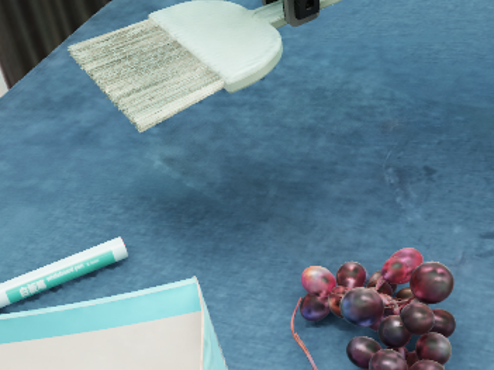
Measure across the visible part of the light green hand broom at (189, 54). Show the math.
Physical span ≈ 12.4 cm
Edge pixels: (101, 90), (284, 17)
Span in the image = √((284 − 101)² + (90 − 17)²) = 197 px
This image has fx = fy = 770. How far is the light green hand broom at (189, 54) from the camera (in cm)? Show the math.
Depth = focal length × physical span ÷ span in the image = 770 × 12.4 ÷ 197 = 48.5 cm
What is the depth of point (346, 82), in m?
0.684
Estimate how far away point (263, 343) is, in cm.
46.6
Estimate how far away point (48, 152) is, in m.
0.693
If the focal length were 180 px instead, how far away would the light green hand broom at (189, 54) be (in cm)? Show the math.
Depth = focal length × physical span ÷ span in the image = 180 × 12.4 ÷ 197 = 11.3 cm
